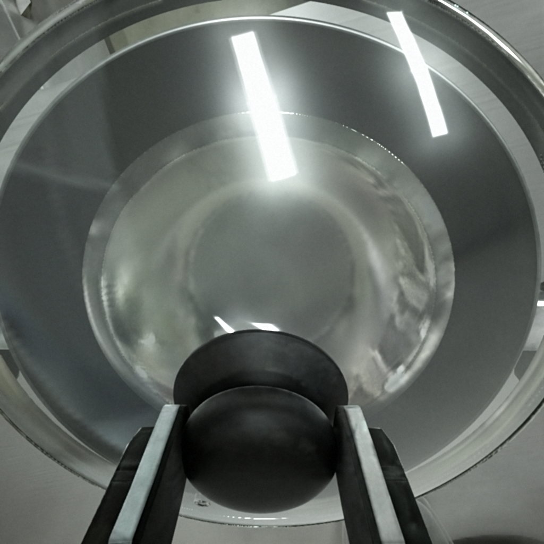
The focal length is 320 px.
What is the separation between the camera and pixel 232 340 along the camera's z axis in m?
0.095

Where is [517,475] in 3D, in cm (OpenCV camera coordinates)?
(26.5, 21.9, 34.0)

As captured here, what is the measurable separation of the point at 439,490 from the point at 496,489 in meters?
0.063

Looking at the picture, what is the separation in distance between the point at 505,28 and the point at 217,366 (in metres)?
0.249

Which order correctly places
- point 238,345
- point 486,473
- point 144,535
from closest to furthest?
point 144,535, point 238,345, point 486,473

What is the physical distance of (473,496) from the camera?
1.163ft

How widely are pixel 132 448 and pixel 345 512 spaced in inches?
2.29

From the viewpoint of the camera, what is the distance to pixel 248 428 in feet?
0.256

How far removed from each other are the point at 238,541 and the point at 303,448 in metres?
0.423

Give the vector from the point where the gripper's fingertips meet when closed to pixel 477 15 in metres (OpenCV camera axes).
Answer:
(0.123, -0.197, 0.084)

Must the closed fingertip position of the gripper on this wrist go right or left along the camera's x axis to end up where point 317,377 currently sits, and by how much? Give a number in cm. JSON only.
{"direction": "right", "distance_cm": 1.7}

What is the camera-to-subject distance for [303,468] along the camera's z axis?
0.082 m

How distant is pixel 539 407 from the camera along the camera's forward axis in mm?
137

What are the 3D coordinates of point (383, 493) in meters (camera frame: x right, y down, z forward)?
(0.024, 0.048, 0.069)

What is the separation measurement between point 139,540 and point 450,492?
416 millimetres

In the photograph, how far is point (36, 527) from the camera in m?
0.378

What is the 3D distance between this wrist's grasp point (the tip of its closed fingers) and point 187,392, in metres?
0.025

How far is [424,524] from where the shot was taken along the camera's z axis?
6.6 cm

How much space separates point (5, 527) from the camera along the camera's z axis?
0.377 meters

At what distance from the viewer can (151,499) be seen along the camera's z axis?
68 mm

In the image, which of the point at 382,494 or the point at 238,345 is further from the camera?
the point at 238,345

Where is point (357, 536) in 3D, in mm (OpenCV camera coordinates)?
(19, 60, 72)

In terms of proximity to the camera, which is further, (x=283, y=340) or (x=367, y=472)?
(x=283, y=340)

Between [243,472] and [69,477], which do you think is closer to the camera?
[243,472]

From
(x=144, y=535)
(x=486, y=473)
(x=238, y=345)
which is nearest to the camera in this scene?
(x=144, y=535)

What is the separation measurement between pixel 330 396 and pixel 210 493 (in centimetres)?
4.4

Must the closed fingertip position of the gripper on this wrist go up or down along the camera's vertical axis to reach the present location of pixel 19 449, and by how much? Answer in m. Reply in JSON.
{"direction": "down", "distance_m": 0.137}
